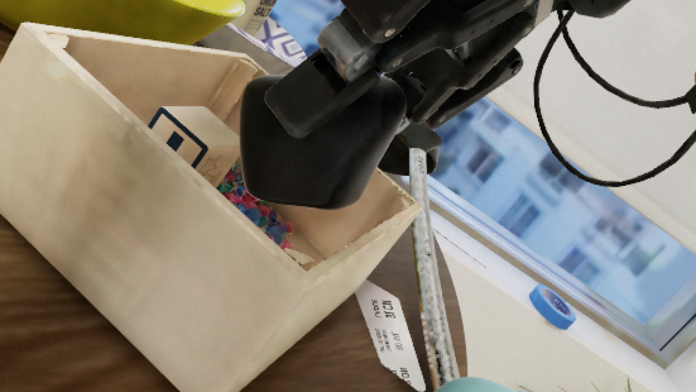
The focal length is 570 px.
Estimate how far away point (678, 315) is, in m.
1.336
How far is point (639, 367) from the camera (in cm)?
118.2
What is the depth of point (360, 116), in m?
0.206
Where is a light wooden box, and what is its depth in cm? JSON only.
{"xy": [102, 233], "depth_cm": 18.7}
